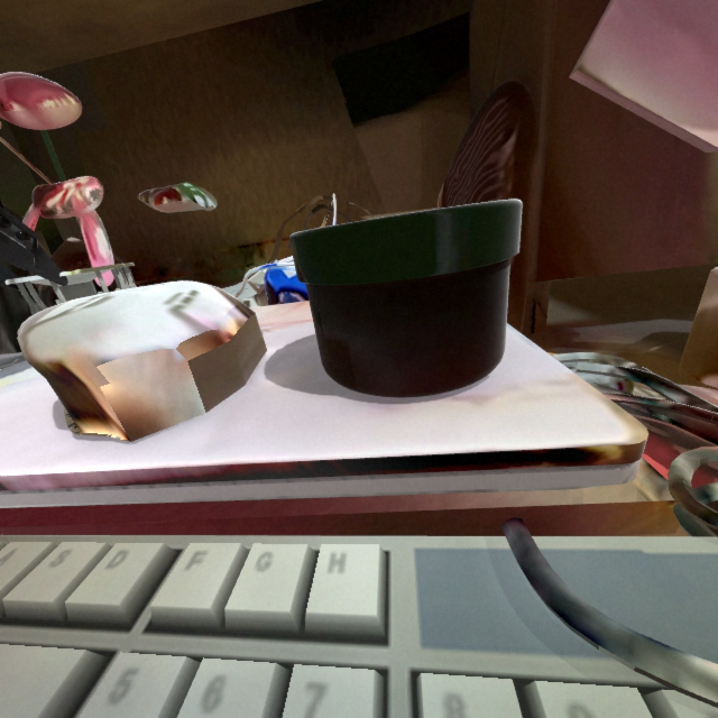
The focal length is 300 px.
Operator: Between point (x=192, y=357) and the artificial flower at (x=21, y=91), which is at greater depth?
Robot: artificial flower at (x=21, y=91)
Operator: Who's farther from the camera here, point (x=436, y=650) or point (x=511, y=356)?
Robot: point (x=511, y=356)
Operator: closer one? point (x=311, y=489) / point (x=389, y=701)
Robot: point (x=389, y=701)
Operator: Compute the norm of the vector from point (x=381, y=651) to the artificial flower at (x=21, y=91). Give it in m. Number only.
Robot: 0.415
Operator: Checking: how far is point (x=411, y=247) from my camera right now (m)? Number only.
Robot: 0.077
